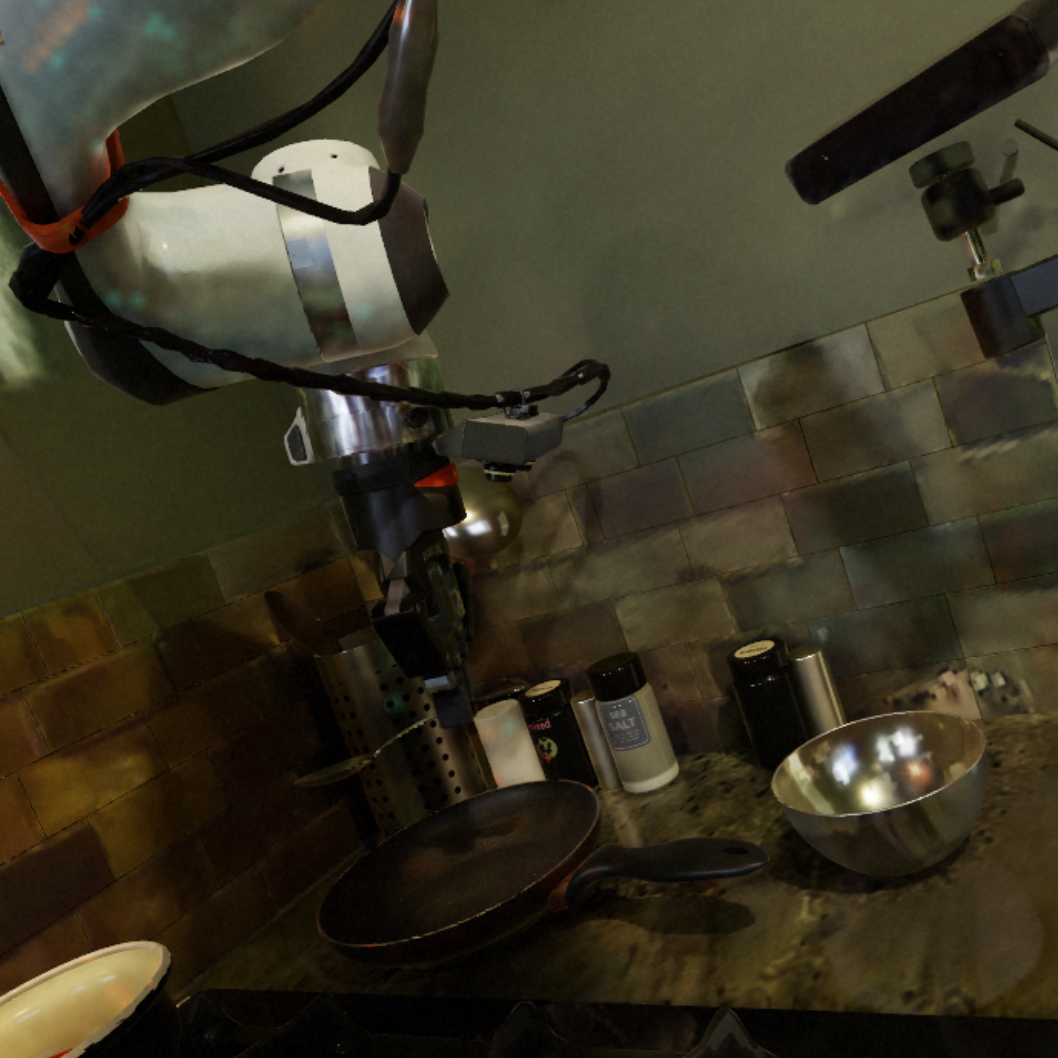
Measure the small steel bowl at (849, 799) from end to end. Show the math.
Physical size ≈ 10.8 cm
Endpoints: (786, 816), (987, 775)
Size in pixels = √((987 − 786)² + (816 − 775)²) = 205 px
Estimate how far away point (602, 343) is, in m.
0.748
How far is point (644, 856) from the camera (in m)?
0.537
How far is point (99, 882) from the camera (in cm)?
64.6
